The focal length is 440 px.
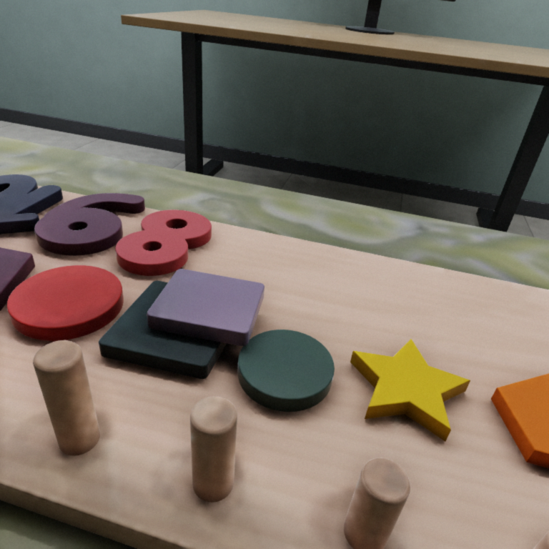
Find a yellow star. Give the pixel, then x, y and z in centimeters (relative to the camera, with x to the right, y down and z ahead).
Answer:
(430, 387), at (4.8, 3.5, 13.6)

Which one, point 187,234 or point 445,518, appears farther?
point 187,234

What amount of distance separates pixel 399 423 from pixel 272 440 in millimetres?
39

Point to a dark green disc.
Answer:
(283, 357)

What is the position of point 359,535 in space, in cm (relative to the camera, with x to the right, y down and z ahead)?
(1.9, 5.8, 9.7)

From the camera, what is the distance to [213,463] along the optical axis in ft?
0.321

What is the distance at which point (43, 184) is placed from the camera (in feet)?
0.892

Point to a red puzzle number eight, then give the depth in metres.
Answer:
(170, 230), 0.204 metres

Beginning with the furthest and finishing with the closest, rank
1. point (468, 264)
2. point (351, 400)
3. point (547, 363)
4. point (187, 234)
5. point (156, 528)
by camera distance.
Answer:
1. point (468, 264)
2. point (187, 234)
3. point (547, 363)
4. point (351, 400)
5. point (156, 528)

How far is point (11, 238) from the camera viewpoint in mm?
199

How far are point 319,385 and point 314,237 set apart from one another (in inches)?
4.89

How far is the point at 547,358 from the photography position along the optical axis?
0.161 metres

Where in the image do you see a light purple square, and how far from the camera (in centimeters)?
[186, 302], 15.1 centimeters

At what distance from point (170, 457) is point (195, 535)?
21 millimetres

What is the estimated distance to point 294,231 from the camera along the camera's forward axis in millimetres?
248

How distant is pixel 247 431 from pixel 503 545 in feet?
0.224

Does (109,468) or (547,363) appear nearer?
(109,468)

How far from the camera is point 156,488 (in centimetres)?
10.8

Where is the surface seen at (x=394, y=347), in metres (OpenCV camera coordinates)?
(0.043, 0.027, 0.159)

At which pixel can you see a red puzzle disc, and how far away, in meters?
(80, 294), 0.160 meters

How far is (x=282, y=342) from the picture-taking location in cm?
14.7

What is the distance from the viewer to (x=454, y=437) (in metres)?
0.128
